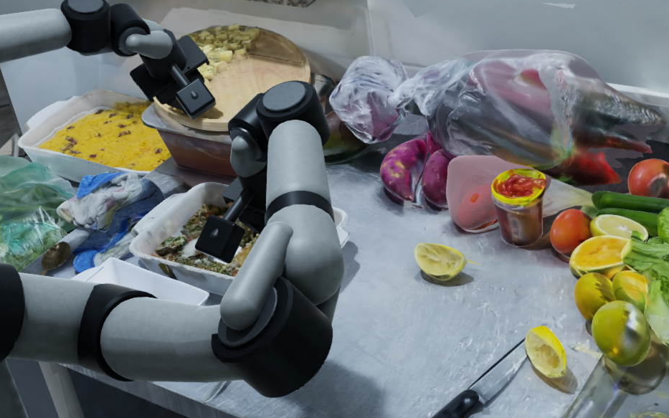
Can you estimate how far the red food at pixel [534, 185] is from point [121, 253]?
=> 60 centimeters.
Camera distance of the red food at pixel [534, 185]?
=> 167 centimeters.
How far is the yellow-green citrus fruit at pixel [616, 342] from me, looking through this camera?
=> 144 centimeters.
